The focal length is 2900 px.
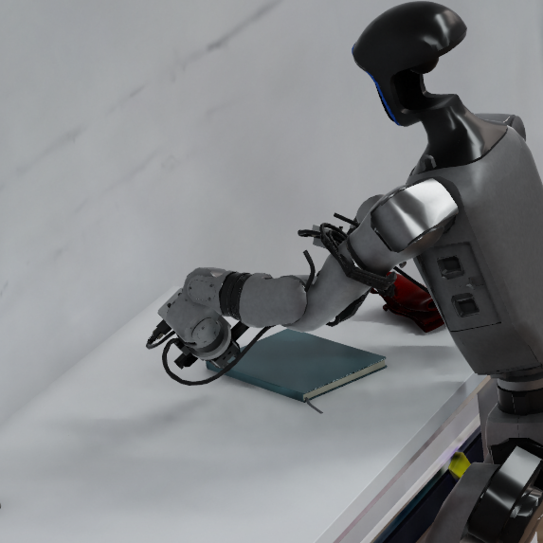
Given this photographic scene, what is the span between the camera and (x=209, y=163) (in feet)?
14.681

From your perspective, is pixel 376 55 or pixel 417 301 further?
pixel 417 301

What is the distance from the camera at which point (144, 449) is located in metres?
3.776

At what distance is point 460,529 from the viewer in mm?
3691

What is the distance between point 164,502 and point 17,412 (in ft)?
1.419

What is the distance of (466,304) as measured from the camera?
12.022 ft

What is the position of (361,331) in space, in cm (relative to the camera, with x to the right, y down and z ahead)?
(12.7, 8.4, 407.7)

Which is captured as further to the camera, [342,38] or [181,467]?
[342,38]

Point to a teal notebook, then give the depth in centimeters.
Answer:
(288,371), 393.6 centimeters

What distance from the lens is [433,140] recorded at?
3647 millimetres

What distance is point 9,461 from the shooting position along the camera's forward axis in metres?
3.801

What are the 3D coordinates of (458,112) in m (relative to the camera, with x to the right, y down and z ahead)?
(0.234, -0.200, 3.643)

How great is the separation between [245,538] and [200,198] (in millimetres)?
1076

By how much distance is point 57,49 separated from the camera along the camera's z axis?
13.315 ft

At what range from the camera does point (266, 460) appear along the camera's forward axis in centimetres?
368.6

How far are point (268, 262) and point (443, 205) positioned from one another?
1109mm

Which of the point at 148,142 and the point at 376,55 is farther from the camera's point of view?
the point at 148,142

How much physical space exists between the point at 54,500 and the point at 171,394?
345 mm
